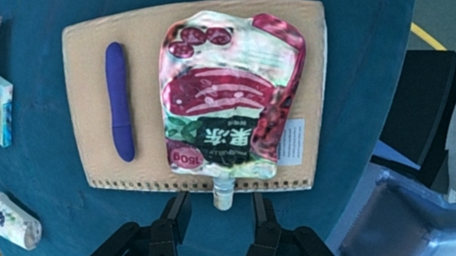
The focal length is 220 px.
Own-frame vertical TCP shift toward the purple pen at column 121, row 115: Up.
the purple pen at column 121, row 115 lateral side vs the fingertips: Left.
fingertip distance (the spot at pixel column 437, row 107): 24.8 cm.
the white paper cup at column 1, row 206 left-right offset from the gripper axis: 34.8 cm to the left.
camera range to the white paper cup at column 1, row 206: 18.5 cm.
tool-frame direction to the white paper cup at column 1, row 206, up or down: Down.
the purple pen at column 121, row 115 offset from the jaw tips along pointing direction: 1.0 cm.
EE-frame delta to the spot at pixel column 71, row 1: 14.7 cm to the left, 17.7 cm up, 4.0 cm forward.
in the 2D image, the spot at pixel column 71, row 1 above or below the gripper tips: Above.
